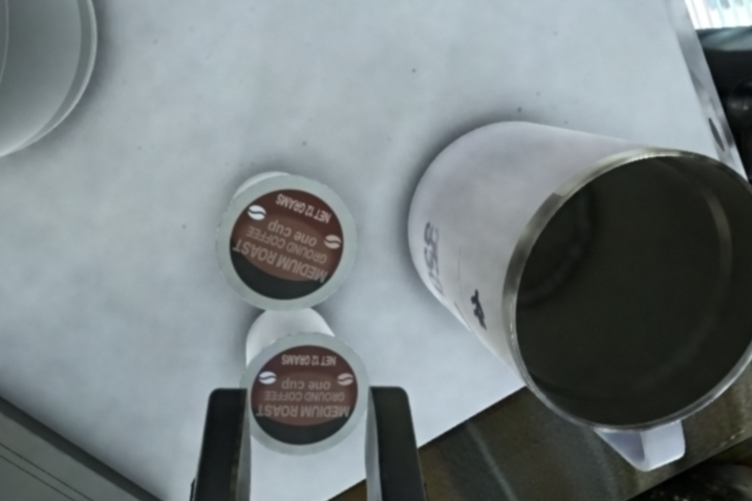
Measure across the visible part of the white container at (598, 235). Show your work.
Physical size ≈ 7.9 cm
Edge pixels: (512, 371), (671, 149)
Size in pixels = √((671 − 512)² + (371 − 149)²) = 273 px
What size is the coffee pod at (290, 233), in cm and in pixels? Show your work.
Physical size ≈ 4.9 cm
Edge pixels: (254, 306), (317, 181)
Size in pixels = √((317 − 254)² + (306 − 181)²) = 140 px
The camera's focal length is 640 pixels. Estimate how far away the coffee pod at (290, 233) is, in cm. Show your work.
Distance from the camera = focal length × physical size ÷ size in pixels = 640 × 4.9 ÷ 140 = 22.4 cm
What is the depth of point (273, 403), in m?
0.235
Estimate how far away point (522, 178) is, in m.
0.203
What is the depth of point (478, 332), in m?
0.220
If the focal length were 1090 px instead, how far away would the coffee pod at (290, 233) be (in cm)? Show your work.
Distance from the camera = focal length × physical size ÷ size in pixels = 1090 × 4.9 ÷ 140 = 38.1 cm
